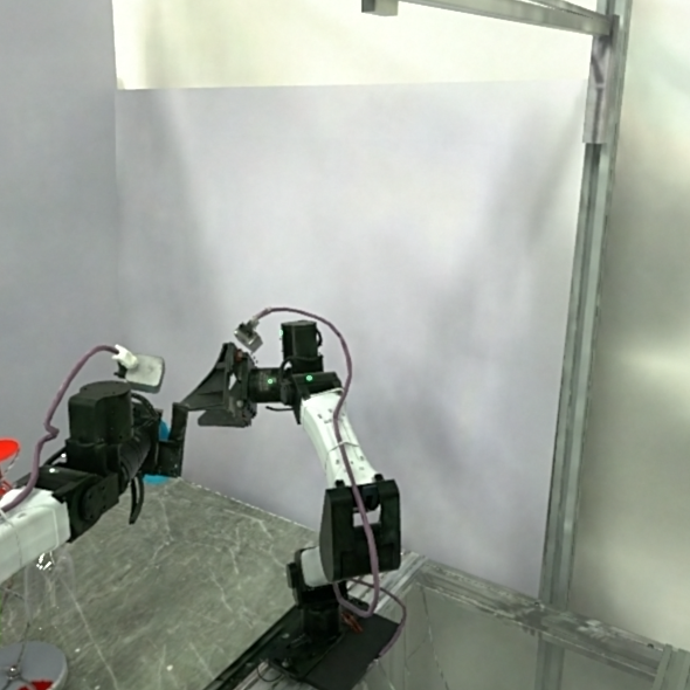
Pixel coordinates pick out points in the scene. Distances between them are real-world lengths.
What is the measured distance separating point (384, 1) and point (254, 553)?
1.123m

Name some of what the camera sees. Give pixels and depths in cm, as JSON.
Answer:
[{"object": "clear wine glass", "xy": [50, 595], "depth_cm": 94.0}, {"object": "silver wine glass rack", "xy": [14, 681], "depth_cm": 105.6}]

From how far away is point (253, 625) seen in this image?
120.5 centimetres

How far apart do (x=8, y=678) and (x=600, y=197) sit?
113.2 cm

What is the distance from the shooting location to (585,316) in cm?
112.4

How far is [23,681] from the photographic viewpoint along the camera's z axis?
105.7 cm

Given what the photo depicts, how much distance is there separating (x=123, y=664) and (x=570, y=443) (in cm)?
79.9

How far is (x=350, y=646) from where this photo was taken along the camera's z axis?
45.20 inches

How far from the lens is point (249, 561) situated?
1368 mm

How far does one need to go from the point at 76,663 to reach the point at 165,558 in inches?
11.10

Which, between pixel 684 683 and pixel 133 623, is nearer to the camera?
pixel 684 683

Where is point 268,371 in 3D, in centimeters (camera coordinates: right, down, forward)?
(-12.1, 4.2, 112.8)

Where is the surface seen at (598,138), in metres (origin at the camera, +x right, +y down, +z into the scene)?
(0.357, -0.291, 1.011)

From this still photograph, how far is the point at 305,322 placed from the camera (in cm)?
113.0

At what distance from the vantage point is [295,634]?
3.822ft

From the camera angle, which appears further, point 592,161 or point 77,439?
point 592,161

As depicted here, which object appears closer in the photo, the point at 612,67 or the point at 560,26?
the point at 560,26

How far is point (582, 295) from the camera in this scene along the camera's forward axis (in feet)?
3.704
